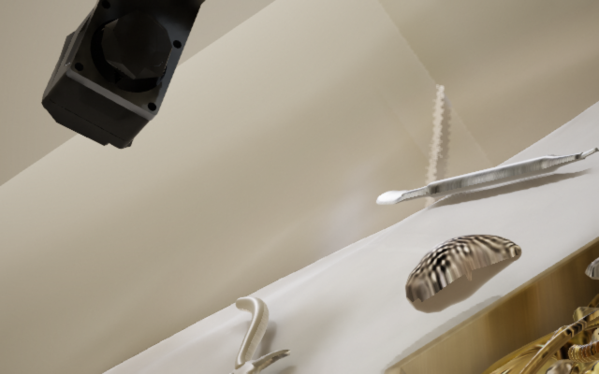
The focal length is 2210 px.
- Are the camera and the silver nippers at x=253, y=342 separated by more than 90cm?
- no
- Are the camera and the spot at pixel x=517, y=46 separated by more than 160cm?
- no
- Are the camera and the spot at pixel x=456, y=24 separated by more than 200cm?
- no
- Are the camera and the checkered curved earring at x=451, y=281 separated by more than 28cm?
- yes
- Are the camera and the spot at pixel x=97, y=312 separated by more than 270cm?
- no
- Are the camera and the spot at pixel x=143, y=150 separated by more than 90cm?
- yes
